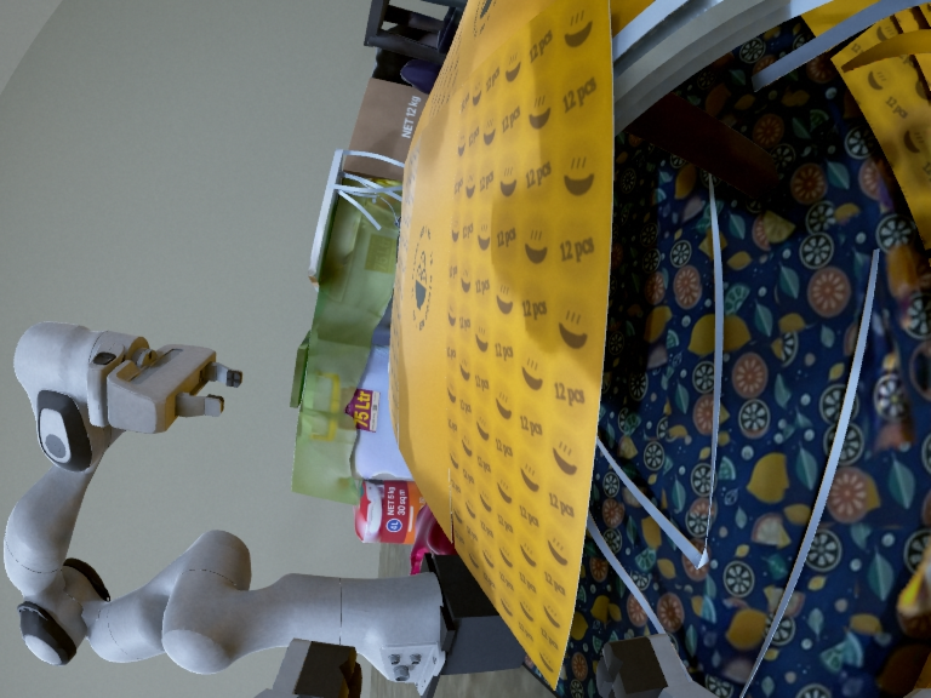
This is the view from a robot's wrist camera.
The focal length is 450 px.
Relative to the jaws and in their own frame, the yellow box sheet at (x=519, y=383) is 23 mm to the right, 21 mm up and 142 mm forward.
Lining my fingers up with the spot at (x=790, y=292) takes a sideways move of 257 mm to the right.
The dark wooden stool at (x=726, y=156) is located 362 mm from the end effector's fingertips.
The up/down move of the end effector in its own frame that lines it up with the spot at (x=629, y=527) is 206 mm down.
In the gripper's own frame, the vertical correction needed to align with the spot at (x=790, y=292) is 63 mm up.
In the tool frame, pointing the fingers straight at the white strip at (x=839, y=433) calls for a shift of 251 mm to the right and 20 mm down.
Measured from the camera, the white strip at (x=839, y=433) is 225 mm away.
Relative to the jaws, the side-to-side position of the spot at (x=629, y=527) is 175 mm to the right.
